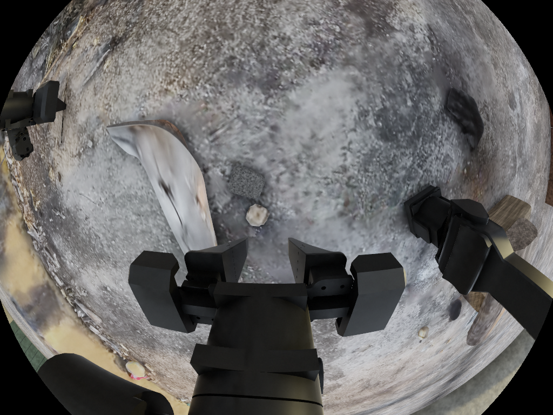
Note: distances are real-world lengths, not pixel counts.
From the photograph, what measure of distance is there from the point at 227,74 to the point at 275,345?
0.876 ft

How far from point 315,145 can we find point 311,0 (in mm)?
216

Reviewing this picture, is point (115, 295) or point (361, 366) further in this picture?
point (361, 366)

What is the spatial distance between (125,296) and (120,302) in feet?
0.156

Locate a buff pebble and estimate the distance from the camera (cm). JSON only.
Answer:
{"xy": [254, 213], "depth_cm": 26.1}

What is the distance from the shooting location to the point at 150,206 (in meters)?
0.264

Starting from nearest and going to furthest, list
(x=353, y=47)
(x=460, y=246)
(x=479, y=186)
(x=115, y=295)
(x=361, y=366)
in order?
(x=460, y=246), (x=353, y=47), (x=479, y=186), (x=115, y=295), (x=361, y=366)

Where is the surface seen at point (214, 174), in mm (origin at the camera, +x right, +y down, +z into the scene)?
(-80, -42, 250)

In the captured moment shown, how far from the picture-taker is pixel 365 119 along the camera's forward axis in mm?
226

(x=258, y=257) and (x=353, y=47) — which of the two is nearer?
(x=353, y=47)

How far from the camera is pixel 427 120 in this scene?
22.1 centimetres

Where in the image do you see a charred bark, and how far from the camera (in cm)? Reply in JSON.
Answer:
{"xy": [473, 129], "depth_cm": 20.2}

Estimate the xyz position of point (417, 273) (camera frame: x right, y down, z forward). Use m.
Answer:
(0.282, 0.131, 0.317)

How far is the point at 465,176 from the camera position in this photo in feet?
0.819

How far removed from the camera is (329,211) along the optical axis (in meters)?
0.269

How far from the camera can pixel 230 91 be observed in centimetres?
21.4

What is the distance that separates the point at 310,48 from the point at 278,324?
278mm

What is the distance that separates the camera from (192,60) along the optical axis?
196 mm

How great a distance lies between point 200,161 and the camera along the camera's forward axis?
24.4 centimetres
